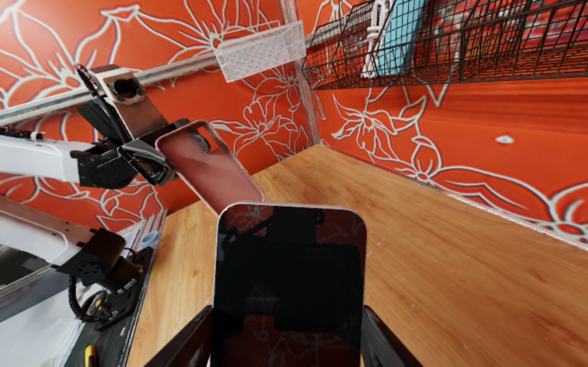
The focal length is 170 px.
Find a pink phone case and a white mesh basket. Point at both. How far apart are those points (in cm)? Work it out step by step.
Pink phone case: at (224, 168), depth ≈ 25.3 cm
White mesh basket: at (266, 32), depth ≈ 47.3 cm
Gap across the image ≈ 39.9 cm
Depth gap = 47.3 − 25.3 = 22.0 cm
Distance = √(gap across the image² + depth gap²) = √(39.9² + 22.0²) = 45.6 cm
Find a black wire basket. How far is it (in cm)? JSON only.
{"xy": [563, 3], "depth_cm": 12.0}
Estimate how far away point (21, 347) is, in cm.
37.1
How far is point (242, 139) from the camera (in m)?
0.722
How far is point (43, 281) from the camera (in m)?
0.534
